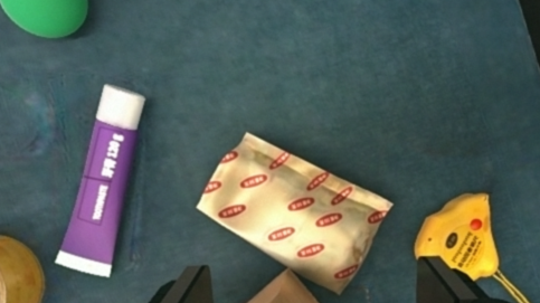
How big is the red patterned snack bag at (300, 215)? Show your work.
Real size ≈ 14.8 cm
Endpoints: (215, 171), (368, 250)
Size in the image = √((368 - 215)² + (250 - 171)²) = 172 px
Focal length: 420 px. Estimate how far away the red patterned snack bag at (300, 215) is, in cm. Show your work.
Distance = focal length × real size / size in the image = 420 × 14.8 / 172 = 36.1 cm
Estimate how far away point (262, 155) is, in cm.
36.8
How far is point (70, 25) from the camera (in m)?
0.35
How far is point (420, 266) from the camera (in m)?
0.15
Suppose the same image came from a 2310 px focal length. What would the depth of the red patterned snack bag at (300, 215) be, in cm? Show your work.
Distance = focal length × real size / size in the image = 2310 × 14.8 / 172 = 198.8 cm
